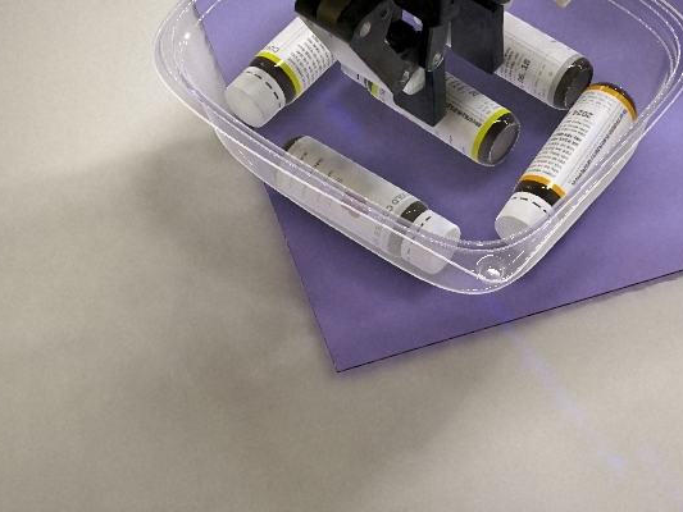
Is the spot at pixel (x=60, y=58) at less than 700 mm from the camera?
No.
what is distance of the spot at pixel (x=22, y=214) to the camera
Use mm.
Approximately 895 mm.
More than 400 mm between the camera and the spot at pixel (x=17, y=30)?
Yes.
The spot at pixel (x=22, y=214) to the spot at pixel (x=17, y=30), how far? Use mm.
Approximately 100 mm.
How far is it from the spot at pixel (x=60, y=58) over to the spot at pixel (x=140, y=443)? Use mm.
Approximately 196 mm.
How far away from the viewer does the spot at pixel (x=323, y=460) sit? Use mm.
Approximately 822 mm.
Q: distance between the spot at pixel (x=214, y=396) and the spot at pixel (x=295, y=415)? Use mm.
Approximately 32 mm.
